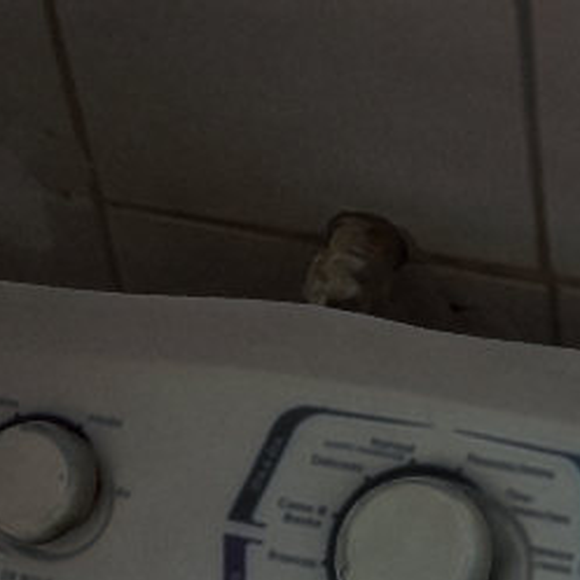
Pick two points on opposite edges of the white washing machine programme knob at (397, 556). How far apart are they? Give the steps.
True span: about 5.7 cm
Edge pixels: (336, 556), (490, 556)
Apparent span = 490 - 336 = 154 px
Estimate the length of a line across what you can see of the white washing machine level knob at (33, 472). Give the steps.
True span: about 4.8 cm
Edge pixels: (33, 420), (33, 544)
Apparent span = 544 - 420 = 124 px
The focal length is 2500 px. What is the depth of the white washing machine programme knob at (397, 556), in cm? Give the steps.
Distance from the camera = focal length * true span / apparent span = 2500 * 5.7 / 154 = 92.5 cm
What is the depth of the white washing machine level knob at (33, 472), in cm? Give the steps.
Distance from the camera = focal length * true span / apparent span = 2500 * 4.8 / 124 = 96.8 cm
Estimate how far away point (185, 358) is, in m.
0.975
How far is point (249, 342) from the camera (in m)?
0.970
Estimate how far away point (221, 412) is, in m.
0.966
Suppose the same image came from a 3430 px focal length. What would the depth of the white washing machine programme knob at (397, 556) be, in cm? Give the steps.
Distance from the camera = focal length * true span / apparent span = 3430 * 5.7 / 154 = 127.0 cm
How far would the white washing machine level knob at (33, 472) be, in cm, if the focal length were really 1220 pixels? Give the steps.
Distance from the camera = focal length * true span / apparent span = 1220 * 4.8 / 124 = 47.2 cm
